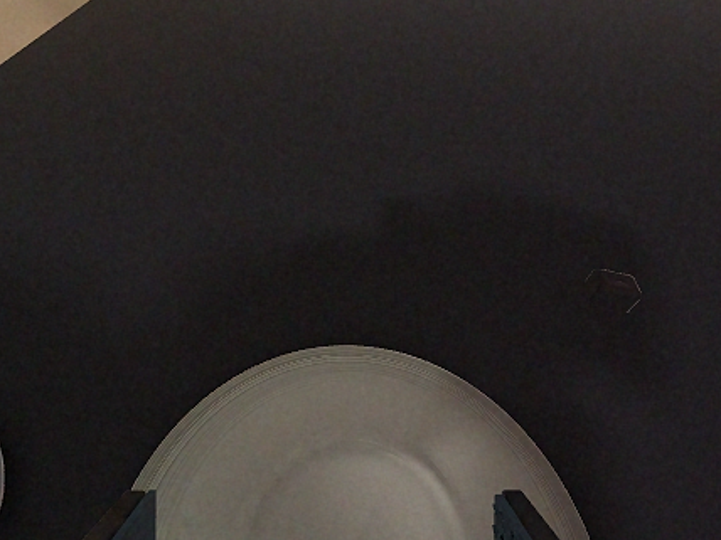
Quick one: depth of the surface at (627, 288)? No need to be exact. 29 cm
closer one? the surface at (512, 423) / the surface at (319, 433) the surface at (319, 433)
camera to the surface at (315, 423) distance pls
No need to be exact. 20 cm
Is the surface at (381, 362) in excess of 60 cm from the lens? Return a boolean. false
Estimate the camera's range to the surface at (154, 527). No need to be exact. 14 cm
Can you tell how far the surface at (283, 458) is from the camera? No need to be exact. 19 cm
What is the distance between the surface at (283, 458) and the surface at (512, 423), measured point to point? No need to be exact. 12 cm
